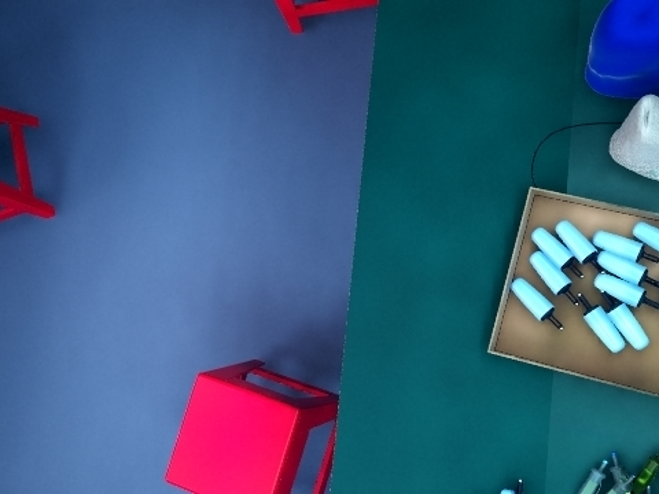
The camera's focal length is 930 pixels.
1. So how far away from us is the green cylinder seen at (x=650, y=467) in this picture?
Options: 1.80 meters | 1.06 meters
1.80 meters
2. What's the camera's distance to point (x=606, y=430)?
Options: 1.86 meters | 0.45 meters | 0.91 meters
1.86 meters
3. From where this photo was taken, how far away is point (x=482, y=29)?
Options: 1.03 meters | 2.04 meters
2.04 meters
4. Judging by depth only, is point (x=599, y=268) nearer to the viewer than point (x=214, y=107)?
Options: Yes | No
Yes
